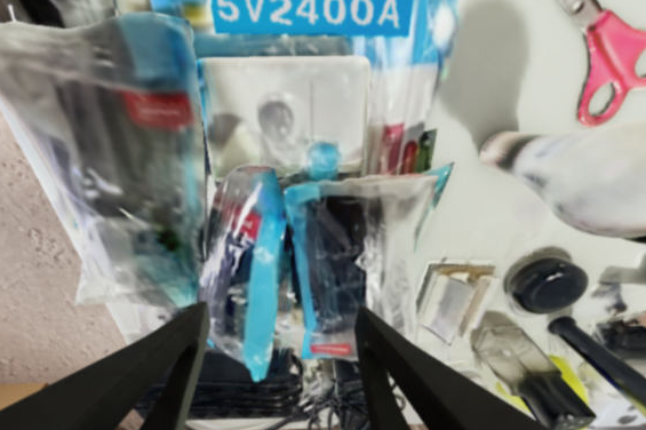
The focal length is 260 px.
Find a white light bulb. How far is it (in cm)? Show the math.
Position in the image: (577, 188)
Opposite edges: (603, 127), (613, 237)
Apparent span = sqrt((613 - 603)^2 + (237 - 127)^2) = 110 px
True span ≈ 5.1 cm
Distance from the camera = focal length * true span / apparent span = 260 * 5.1 / 110 = 12.1 cm
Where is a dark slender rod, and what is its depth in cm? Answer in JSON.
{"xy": [617, 377], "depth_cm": 23.0}
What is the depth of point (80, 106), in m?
0.12
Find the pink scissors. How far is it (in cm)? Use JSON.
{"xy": [611, 65], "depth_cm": 17.2}
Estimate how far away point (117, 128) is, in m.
0.13
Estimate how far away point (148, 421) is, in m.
0.09
